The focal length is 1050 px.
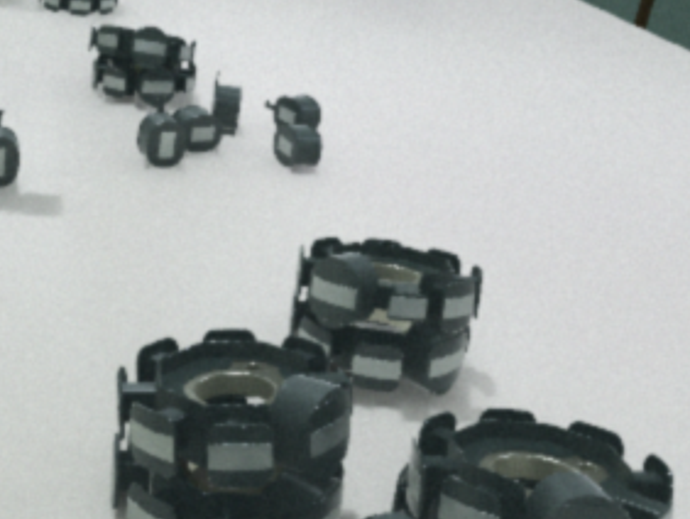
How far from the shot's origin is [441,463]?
37.4cm

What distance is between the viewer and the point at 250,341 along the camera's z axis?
1.336 ft

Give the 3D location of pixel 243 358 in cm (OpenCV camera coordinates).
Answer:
(-4.0, 3.8, 40.7)

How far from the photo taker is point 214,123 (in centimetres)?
73.1

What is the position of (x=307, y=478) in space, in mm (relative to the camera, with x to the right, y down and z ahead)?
(-14, 75, 368)

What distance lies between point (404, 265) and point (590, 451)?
150 mm

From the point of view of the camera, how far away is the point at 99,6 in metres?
1.054

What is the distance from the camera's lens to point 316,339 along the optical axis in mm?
488

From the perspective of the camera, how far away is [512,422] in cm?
40.5

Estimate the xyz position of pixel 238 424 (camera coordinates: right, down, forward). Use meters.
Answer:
(-0.035, 0.053, 0.342)

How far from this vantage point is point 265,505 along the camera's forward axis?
36.4 cm

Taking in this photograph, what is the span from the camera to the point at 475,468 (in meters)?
0.362

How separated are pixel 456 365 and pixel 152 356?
15.7 centimetres

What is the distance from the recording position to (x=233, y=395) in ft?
1.354
